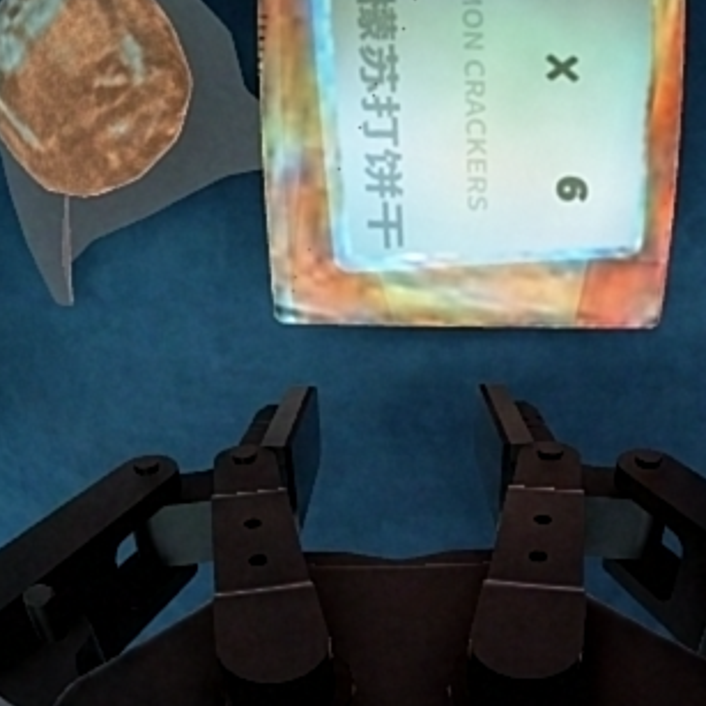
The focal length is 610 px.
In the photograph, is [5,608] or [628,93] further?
[628,93]

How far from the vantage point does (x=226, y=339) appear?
208 mm

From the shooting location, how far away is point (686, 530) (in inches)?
3.36

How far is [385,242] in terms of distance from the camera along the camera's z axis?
13.6 cm

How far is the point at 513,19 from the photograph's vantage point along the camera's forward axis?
0.110 metres

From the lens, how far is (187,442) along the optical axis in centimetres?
23.1

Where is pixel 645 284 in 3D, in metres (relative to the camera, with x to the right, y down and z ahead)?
(0.067, -0.015, 0.128)

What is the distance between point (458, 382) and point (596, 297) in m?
0.073

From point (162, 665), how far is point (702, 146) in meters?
0.181

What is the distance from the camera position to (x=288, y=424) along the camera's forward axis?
0.132 meters

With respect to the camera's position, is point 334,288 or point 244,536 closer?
point 244,536

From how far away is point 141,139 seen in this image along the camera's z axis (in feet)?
0.526

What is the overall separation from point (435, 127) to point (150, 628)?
29.3 cm

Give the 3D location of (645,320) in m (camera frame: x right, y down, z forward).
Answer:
(0.069, -0.007, 0.132)

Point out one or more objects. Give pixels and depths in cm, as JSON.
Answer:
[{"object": "brown bread", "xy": [106, 123], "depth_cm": 15.7}]

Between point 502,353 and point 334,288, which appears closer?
point 334,288

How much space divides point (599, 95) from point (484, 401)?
0.246 ft

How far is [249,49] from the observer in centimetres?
16.5
